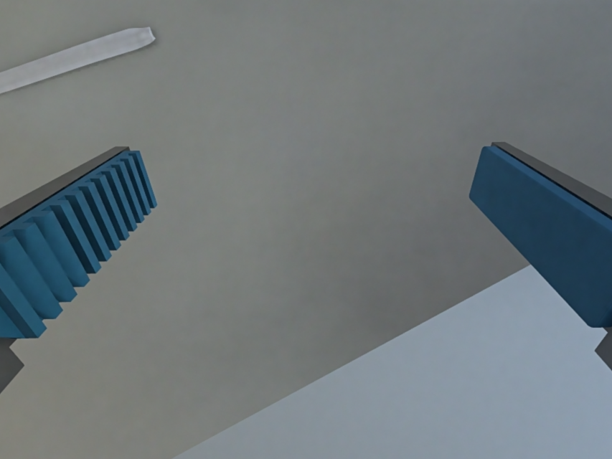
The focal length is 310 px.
Find the distance between the spot at pixel (603, 293) and the camera.
Answer:
Estimated at 4.6 cm.
The stray white stick seen at (19, 80) is how far from the camera?
Answer:
Around 19.6 cm.
Depth reading at the spot at pixel (74, 206)?
Answer:
Roughly 6.3 cm from the viewpoint.
hey which is further back, the spot at pixel (120, 213) or the spot at pixel (587, 310)
Answer:
The farther one is the spot at pixel (120, 213).
Find the distance between the spot at pixel (86, 200) and the camera.
Answer:
6.7 cm.
At what distance from the camera does the spot at pixel (535, 244) appear?
Answer:
Maybe 6.1 cm.
